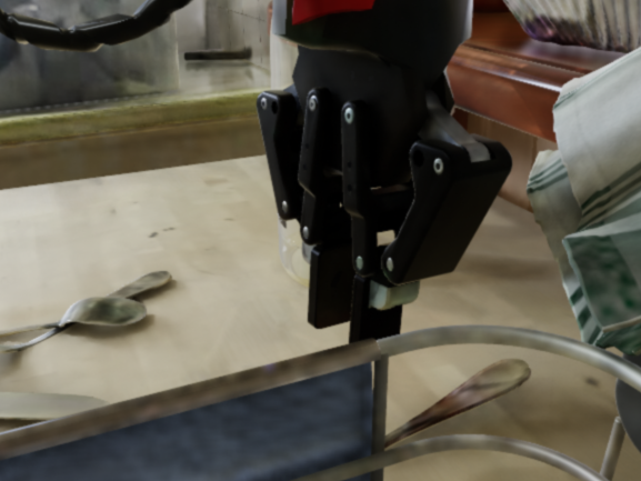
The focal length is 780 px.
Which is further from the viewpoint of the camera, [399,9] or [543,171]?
[543,171]

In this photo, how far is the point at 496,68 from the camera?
0.461 metres

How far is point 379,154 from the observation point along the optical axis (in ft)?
0.943

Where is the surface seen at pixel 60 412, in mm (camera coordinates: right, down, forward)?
(-132, 88, 397)

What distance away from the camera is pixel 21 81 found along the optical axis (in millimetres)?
1184

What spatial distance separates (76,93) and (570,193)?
1.063 metres

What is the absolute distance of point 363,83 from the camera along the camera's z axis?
28.8 cm

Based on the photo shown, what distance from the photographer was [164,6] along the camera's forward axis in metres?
0.260

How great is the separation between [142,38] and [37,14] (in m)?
0.161

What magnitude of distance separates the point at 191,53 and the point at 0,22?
1.337m

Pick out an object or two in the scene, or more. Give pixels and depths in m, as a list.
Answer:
- small spoon (86, 308): 0.485 m
- large spoon (502, 373): 0.405 m

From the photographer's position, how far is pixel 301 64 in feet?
1.058

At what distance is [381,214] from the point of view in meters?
0.311

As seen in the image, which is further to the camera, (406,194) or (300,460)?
(406,194)

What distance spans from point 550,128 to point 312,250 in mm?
164

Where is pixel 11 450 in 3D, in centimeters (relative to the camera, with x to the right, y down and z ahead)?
(-7.1, 4.8, 17.9)

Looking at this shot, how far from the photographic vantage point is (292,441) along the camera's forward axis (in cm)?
21.9

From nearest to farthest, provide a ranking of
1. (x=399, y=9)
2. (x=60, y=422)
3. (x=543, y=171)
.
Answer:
(x=60, y=422) < (x=399, y=9) < (x=543, y=171)
